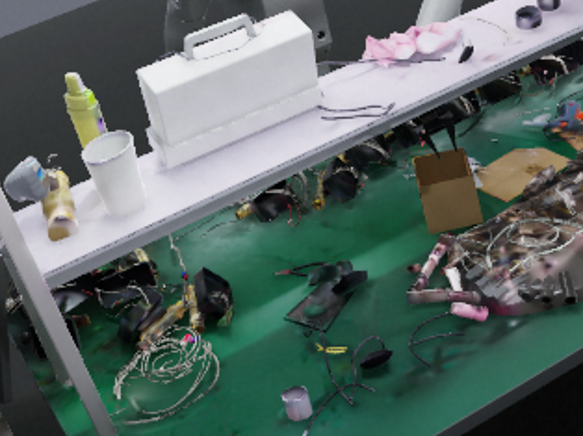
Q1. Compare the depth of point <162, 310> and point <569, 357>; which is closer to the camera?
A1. Point <569, 357>

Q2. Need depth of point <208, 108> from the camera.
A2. 240 centimeters

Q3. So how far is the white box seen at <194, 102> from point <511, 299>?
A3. 84 centimeters

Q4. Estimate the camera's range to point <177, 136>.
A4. 240 centimeters

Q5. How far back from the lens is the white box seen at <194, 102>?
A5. 237 centimeters

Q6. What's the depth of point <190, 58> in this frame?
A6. 236 centimeters

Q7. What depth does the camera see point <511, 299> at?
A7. 252 centimeters

